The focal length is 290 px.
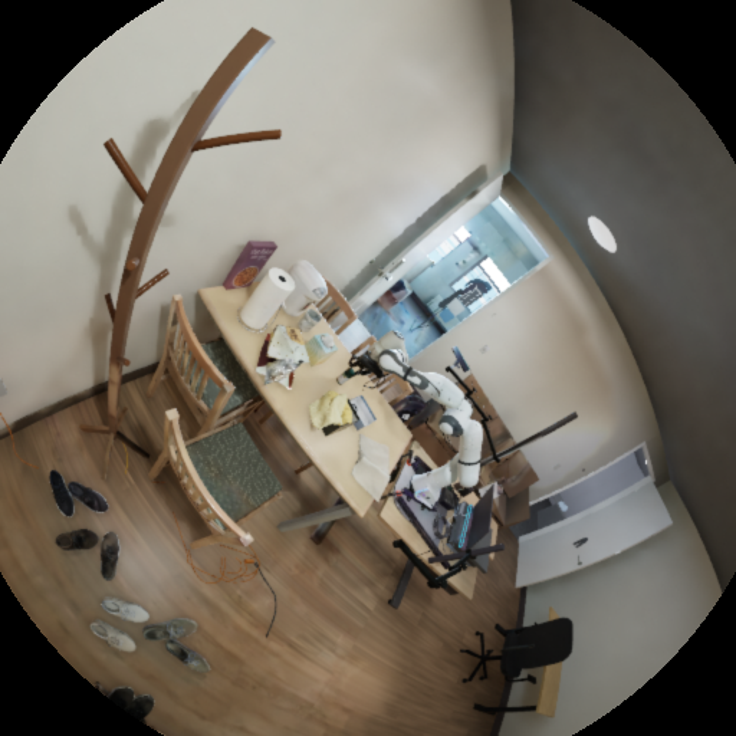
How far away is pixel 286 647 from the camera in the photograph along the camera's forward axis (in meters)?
1.077

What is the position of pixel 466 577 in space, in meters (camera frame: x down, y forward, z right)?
(1.323, 1.427, 0.623)

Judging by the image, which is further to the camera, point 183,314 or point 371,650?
point 371,650

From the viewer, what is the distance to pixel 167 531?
43.09 inches

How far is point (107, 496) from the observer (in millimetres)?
940

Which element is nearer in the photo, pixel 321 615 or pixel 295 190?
pixel 295 190

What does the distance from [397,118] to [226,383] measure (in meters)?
1.351

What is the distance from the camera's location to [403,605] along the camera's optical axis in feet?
5.854

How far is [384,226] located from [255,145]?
150.1 cm

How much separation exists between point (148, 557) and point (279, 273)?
1567 millimetres

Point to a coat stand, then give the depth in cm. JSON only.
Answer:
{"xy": [200, 118], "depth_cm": 28.9}

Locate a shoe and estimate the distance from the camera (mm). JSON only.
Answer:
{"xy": [65, 495], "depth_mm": 725}

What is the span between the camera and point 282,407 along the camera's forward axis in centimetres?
120.4

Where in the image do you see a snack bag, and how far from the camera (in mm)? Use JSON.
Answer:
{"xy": [289, 348], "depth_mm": 1260}

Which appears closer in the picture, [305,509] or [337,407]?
[337,407]

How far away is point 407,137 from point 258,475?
6.094ft

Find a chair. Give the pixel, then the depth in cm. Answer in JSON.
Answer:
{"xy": [341, 304], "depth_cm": 195.1}

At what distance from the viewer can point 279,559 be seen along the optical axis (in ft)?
4.758

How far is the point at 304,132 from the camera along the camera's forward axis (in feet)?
2.622

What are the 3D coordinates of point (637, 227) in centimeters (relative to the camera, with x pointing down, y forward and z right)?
(-82.8, 103.3, 159.2)

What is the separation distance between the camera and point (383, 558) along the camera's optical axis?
6.491 ft

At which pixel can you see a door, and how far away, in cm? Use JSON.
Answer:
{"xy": [436, 227], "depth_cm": 226.2}
